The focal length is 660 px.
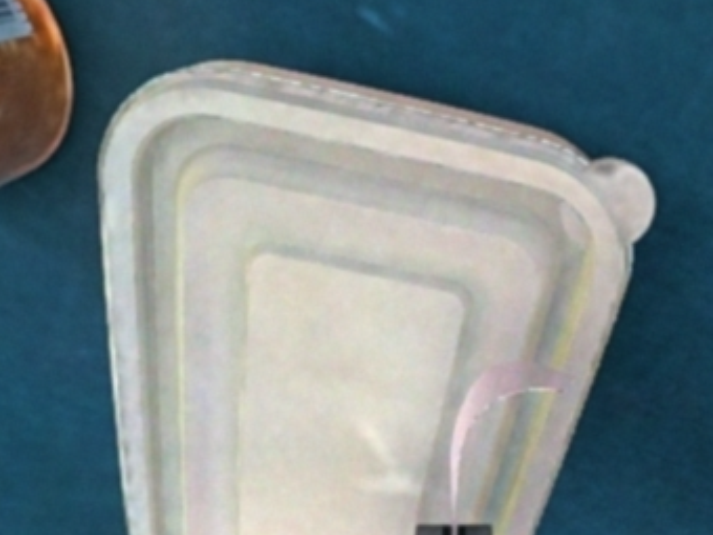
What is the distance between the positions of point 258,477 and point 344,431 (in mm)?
33

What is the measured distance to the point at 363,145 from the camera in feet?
0.48

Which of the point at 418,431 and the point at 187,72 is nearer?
the point at 187,72

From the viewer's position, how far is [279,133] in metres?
0.15

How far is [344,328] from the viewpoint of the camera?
165 millimetres

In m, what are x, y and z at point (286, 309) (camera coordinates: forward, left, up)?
(0.166, 0.017, -0.011)

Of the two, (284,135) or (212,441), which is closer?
(284,135)

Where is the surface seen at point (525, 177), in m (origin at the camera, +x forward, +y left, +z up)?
(0.141, -0.037, 0.020)

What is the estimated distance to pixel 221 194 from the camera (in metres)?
0.16

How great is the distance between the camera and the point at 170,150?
0.16 metres

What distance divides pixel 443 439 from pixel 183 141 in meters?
0.10

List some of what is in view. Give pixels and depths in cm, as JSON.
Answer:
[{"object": "cream container", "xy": [338, 84], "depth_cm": 15.6}, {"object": "pink paper strip", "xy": [495, 380], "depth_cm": 10.5}]

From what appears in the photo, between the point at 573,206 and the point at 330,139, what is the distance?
55mm

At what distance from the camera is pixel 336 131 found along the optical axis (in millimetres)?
145

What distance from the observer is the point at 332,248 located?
0.16 meters

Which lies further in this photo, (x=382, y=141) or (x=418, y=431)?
(x=418, y=431)

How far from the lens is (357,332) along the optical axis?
0.17 m
